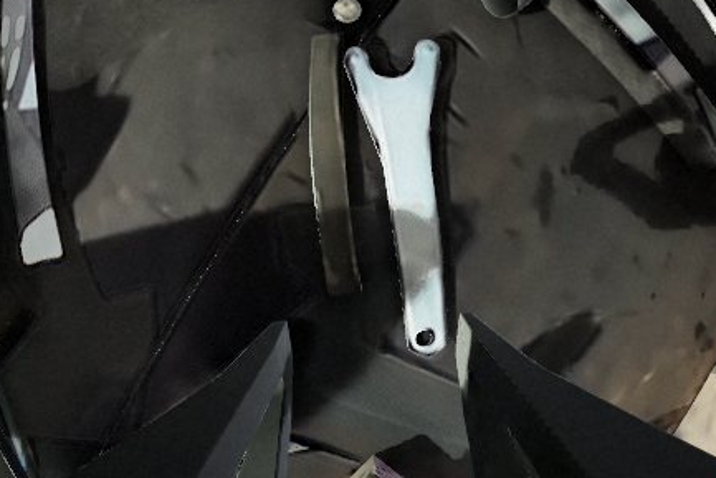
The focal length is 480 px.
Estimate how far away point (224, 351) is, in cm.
20.6
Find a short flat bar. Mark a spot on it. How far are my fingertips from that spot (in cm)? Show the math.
Where the fingertips would meet: at (373, 336), depth ≈ 11.8 cm
Short flat bar: at (331, 230), depth ≈ 20.2 cm
Forward = object depth - fingertip depth = 20.2 - 11.8 = 8.4 cm
Right of the fingertips ≈ -1.6 cm
Down from the fingertips ≈ -2.3 cm
Total distance = √(forward² + right² + down²) = √(8.4² + (-1.6)² + (-2.3)²) = 8.9 cm
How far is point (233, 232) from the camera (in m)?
0.208
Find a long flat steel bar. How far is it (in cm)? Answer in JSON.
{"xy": [28, 179], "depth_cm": 20.5}
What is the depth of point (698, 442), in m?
1.050
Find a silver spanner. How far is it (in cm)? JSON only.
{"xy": [392, 136], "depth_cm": 20.3}
